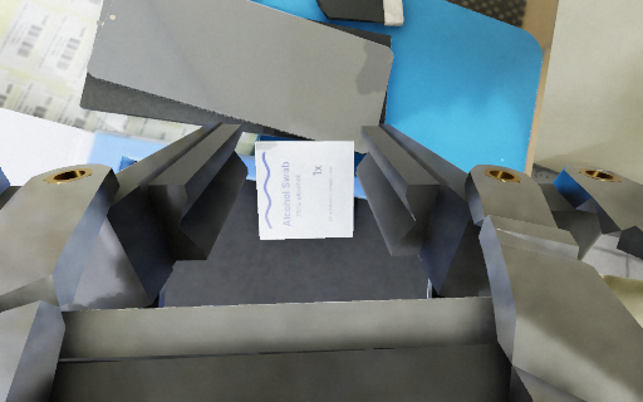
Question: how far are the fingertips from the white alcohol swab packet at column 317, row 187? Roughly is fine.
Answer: 1 inch

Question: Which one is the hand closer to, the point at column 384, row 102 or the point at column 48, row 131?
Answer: the point at column 384, row 102

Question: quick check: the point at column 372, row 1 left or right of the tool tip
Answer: right

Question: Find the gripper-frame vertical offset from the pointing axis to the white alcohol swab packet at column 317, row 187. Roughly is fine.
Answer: down 1 inch

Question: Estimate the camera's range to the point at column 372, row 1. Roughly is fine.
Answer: 6 inches

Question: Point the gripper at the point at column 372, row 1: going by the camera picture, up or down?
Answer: up

